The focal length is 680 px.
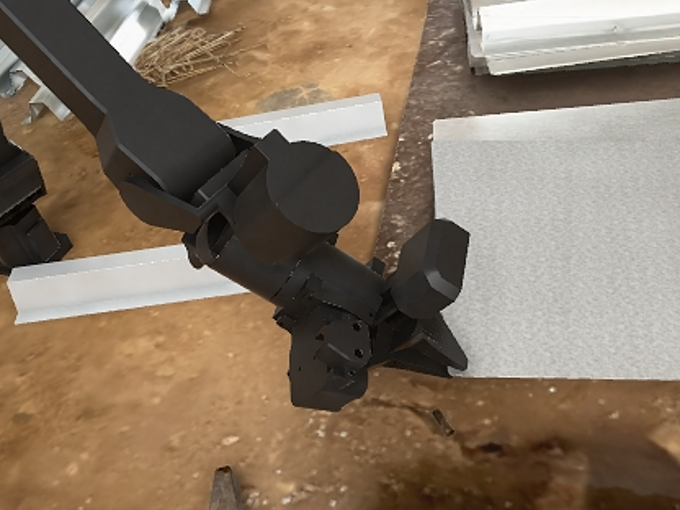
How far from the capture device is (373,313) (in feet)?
1.496

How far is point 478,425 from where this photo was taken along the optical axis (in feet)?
1.793

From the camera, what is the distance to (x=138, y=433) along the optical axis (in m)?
0.592

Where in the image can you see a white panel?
(538, 250)

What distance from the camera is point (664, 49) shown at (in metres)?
0.737

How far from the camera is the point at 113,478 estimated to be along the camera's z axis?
0.565 meters

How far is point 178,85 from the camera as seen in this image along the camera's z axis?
103.3 cm

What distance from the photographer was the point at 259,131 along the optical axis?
2.830 ft

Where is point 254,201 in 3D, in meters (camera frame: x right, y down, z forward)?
(-0.048, -0.030, 0.388)

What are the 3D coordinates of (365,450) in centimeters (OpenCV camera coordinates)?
(2.1, 15.6, 54.7)

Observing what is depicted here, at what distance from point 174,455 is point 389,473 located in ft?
0.593

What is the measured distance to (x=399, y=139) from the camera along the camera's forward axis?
83.0cm

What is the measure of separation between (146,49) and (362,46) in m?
0.358
